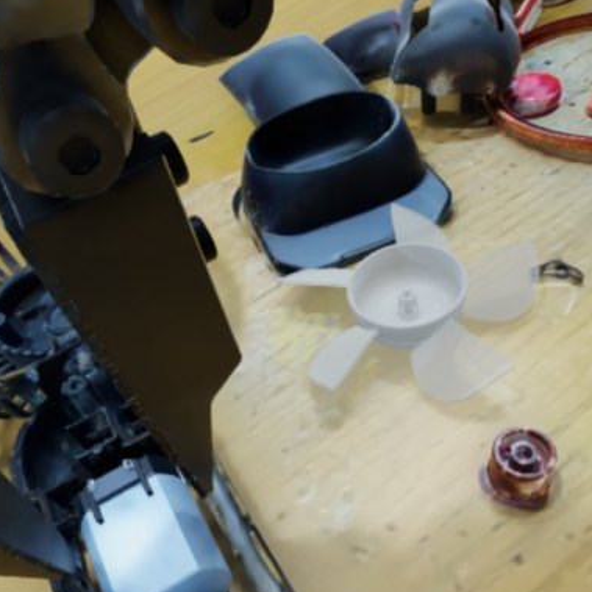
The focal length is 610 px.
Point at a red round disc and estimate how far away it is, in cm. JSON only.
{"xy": [533, 96], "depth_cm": 17.4}
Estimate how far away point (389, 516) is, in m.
0.11
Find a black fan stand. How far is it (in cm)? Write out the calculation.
Position in the image: (342, 169)
Edge pixels: (248, 220), (415, 141)
Size in the image = √((415 - 248)² + (220 - 141)²) = 185 px
Physical size ≈ 4.8 cm
Depth = focal length × physical size / size in the image = 610 × 4.8 / 185 = 15.8 cm
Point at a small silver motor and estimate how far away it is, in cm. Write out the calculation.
Position in the image: (130, 550)
Edge pixels: (99, 584), (209, 530)
Size in the image = √((209 - 99)² + (584 - 530)²) = 123 px
Physical size ≈ 1.9 cm
Depth = focal length × physical size / size in the image = 610 × 1.9 / 123 = 9.4 cm
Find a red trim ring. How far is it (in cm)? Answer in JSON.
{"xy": [527, 128], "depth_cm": 16.5}
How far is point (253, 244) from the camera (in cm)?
16.5
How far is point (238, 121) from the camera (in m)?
0.20
